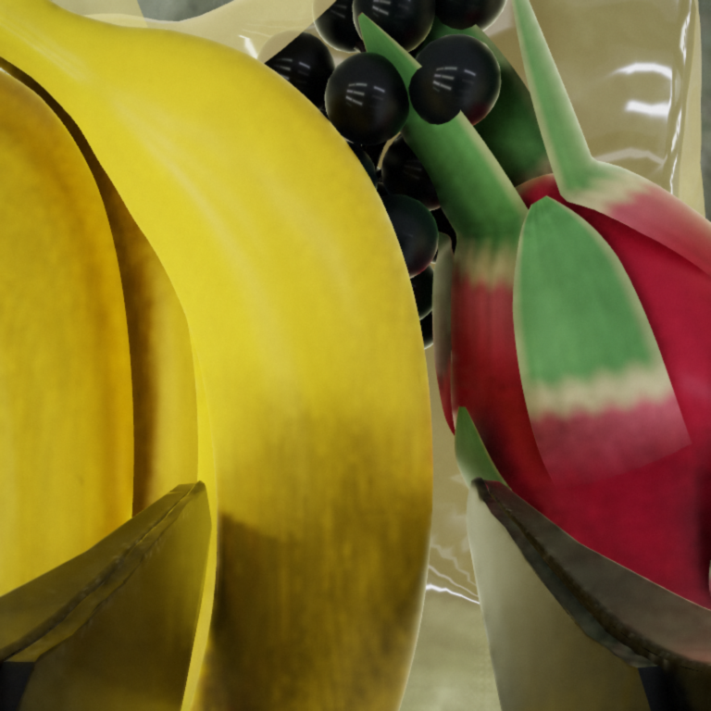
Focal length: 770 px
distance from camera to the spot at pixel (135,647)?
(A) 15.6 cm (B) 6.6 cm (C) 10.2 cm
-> C
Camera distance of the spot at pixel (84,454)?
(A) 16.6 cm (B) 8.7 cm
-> A
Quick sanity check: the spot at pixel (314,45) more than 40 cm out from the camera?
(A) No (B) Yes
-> A
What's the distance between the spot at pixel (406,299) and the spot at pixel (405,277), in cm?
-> 0.4 cm
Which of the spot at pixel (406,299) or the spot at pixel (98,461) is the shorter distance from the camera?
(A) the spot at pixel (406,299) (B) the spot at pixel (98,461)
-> A
